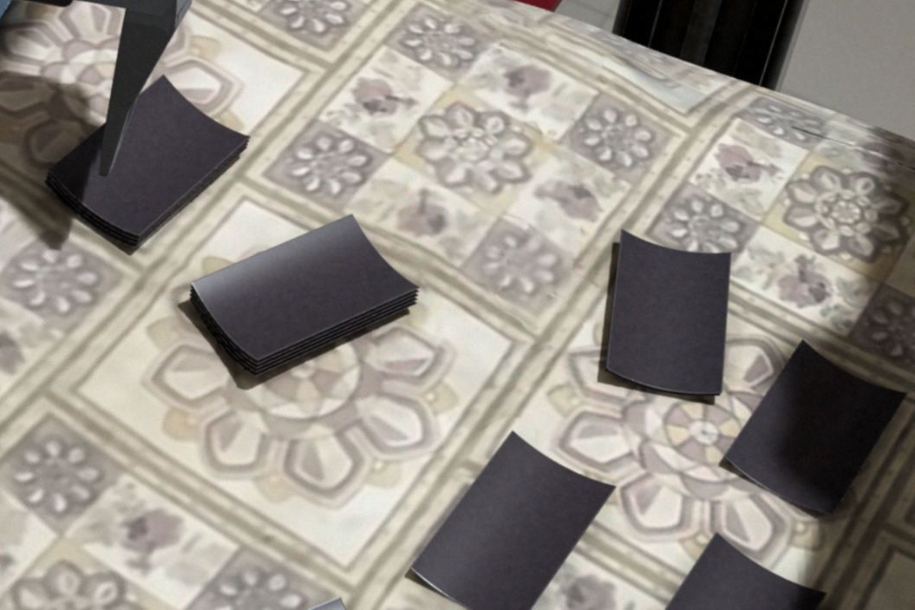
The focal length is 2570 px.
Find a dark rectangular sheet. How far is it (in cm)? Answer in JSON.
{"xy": [481, 546], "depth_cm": 99.5}
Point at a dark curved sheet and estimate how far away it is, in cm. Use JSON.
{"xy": [661, 305], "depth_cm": 109.0}
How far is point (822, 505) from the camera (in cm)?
102.5
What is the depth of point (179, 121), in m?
1.119
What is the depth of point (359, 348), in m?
1.056
